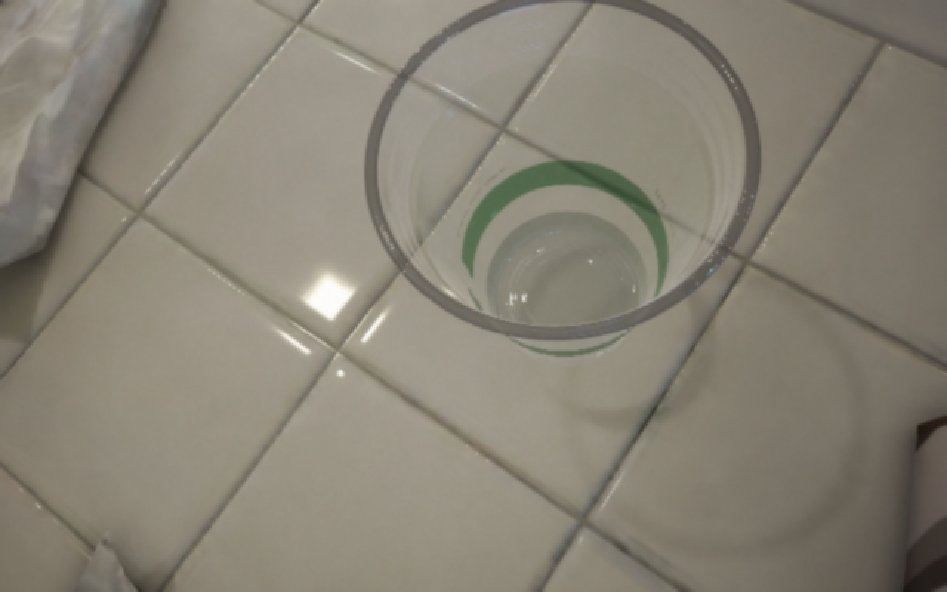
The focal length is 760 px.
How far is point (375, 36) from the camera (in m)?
0.339
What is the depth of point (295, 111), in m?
0.332
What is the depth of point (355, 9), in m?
0.345
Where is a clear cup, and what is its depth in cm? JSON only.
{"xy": [546, 110], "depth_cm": 23.3}
